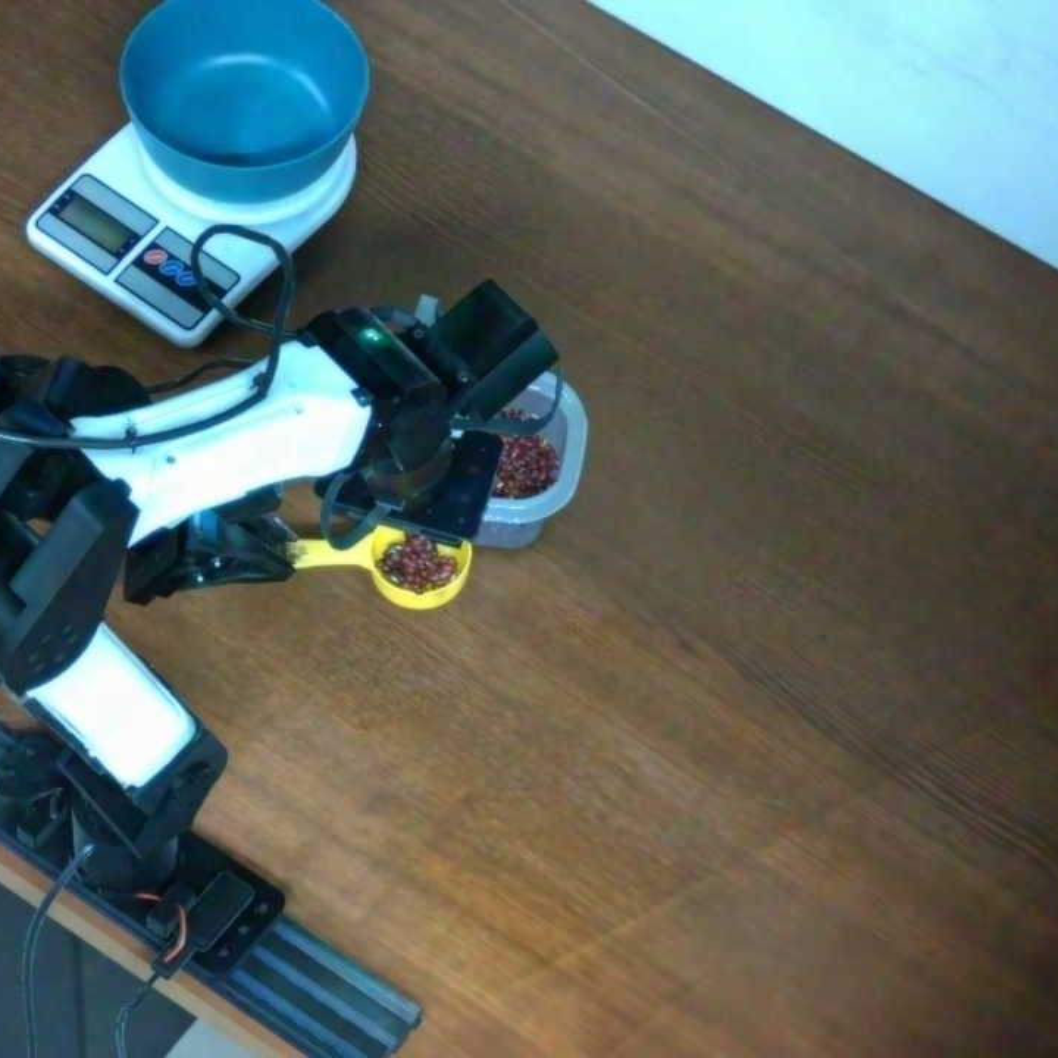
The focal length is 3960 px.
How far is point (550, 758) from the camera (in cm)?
249.2
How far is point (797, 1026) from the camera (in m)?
2.39
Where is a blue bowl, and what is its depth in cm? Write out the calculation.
Position in the image: (191, 93)
Edges: (126, 102), (364, 102)
Apparent size = 364 − 126 = 238 px
Physical size ≈ 16.1 cm
Distance = focal length × physical size ÷ apparent size = 3960 × 16.1 ÷ 238 = 267.9 cm
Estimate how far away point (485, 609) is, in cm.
255.4
